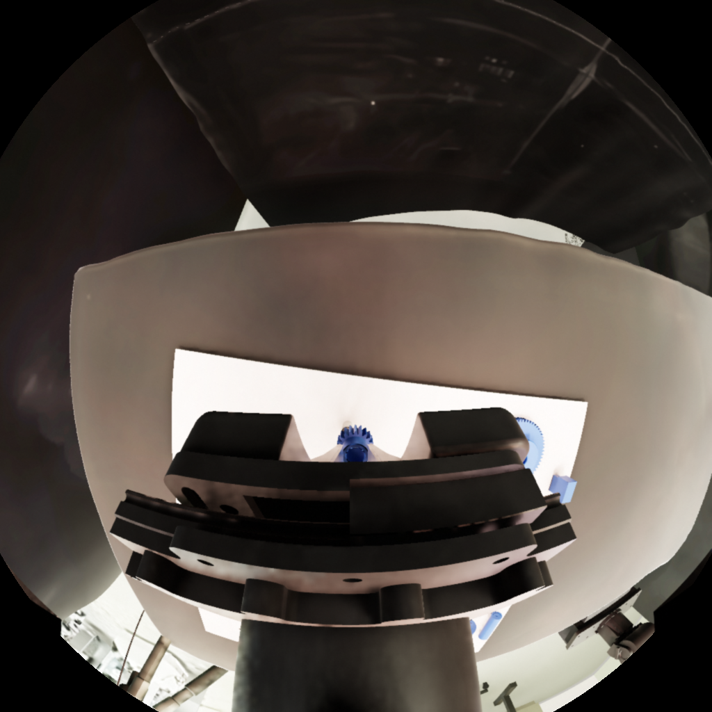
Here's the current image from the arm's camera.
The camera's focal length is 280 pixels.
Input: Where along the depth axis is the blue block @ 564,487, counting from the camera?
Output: From where the picture was taken, the blue block @ 564,487 is about 0.184 meters away.
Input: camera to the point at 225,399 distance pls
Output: In this image, the depth of the point at 225,399 is roughly 0.204 meters.
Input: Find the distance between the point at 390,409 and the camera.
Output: The camera is separated from the point at 390,409 by 0.205 meters.
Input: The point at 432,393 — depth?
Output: The camera sees the point at 432,393 at a depth of 0.205 meters.
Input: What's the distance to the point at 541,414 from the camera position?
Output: Relative to the camera, the point at 541,414 sits at a depth of 0.206 meters.
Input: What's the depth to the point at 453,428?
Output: The depth of the point at 453,428 is 0.045 meters.
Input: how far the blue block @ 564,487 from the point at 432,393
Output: The segment joining the blue block @ 564,487 and the point at 432,393 has a length of 0.160 meters.
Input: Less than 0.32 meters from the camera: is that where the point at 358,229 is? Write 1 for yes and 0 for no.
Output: 1
